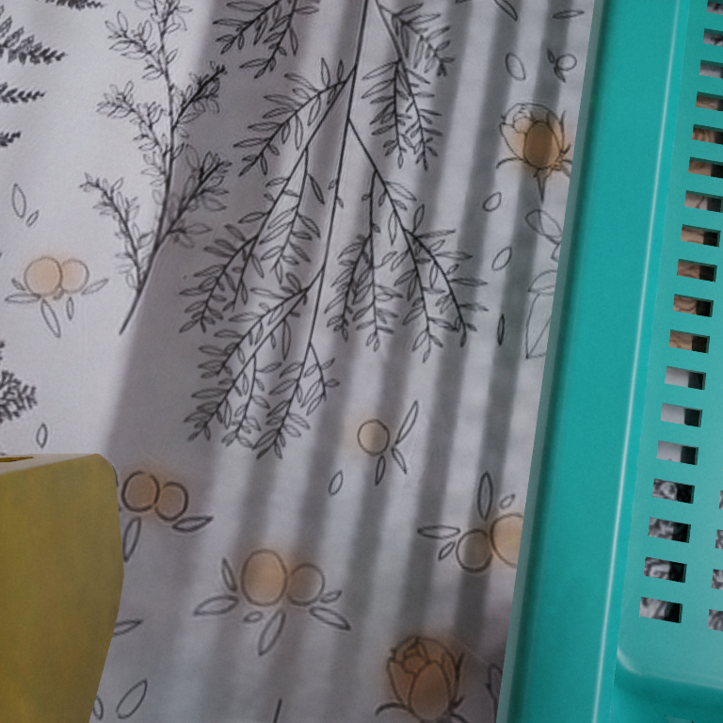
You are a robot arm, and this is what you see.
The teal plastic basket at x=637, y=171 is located 6.4 centimetres from the end effector's fingertips.
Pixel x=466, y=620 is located 14.2 centimetres from the end effector's fingertips.
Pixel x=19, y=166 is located 19.4 centimetres from the end effector's fingertips.
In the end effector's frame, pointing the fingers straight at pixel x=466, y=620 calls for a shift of 1.9 centimetres right and 8.7 centimetres down.
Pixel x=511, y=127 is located 17.9 centimetres from the end effector's fingertips.
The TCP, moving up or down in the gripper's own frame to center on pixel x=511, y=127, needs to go 2.3 centimetres up.
